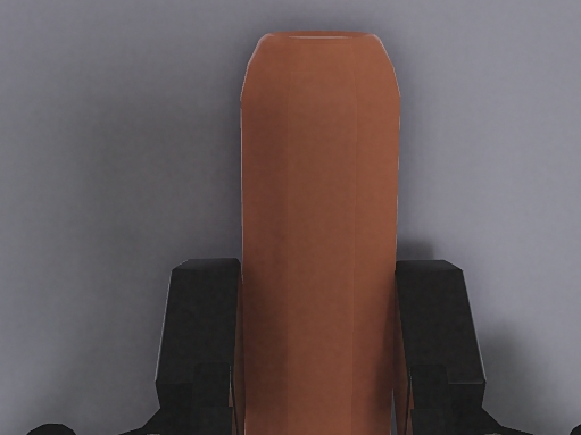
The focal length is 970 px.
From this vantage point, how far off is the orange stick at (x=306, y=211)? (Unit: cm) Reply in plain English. Seen from the camera, the orange stick at (x=306, y=211) lies at a depth of 11.1cm.
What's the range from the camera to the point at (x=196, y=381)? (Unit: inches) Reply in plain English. The point at (x=196, y=381) lies at roughly 4.1in from the camera.
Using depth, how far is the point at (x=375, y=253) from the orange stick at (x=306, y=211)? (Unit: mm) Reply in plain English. The orange stick at (x=306, y=211) lies at a distance from the point at (x=375, y=253) of about 10mm.
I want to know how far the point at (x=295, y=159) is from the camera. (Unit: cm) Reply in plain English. The estimated depth of the point at (x=295, y=159) from the camera is 10.9cm.
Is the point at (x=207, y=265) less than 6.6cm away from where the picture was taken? no
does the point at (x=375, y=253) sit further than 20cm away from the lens no
